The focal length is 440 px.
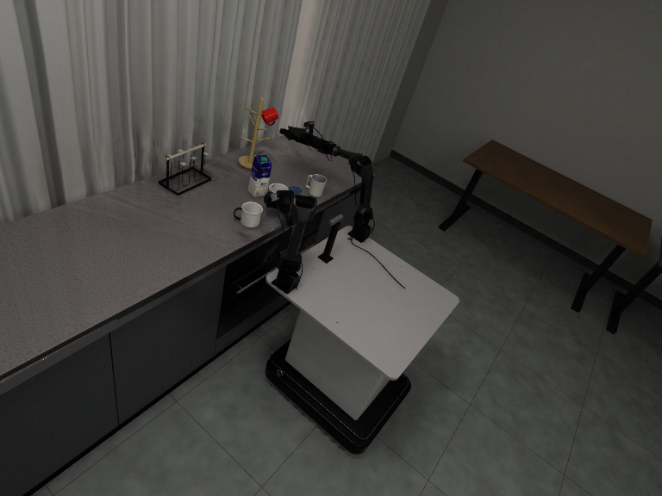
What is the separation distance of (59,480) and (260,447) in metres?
0.852

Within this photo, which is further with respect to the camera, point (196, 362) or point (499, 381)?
point (499, 381)

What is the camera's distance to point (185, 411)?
7.133ft

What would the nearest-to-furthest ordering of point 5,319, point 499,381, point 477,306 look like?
point 5,319 → point 499,381 → point 477,306

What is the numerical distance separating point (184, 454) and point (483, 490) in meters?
1.518

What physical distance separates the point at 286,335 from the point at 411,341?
103.8 cm

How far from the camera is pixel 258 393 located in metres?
2.344

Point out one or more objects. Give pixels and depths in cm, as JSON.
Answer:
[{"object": "white cup", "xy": [253, 218], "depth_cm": 198.9}, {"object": "black wire rack", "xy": [183, 152], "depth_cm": 203.9}, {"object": "wooden mug tree", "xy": [247, 163], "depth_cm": 242.6}]

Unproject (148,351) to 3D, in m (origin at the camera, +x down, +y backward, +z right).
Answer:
(0.436, -1.826, -0.765)

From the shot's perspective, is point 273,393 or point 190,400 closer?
point 190,400

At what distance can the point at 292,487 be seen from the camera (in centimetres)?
202.7

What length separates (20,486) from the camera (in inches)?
64.54

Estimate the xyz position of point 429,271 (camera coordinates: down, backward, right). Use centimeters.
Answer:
(19.4, -355.4, 80.6)

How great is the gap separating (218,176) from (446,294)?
132.5 centimetres

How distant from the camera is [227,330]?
2312 mm

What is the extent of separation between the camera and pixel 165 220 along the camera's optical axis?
1.918 m

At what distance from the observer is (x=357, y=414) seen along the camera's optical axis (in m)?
2.149

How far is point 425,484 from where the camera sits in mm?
2199
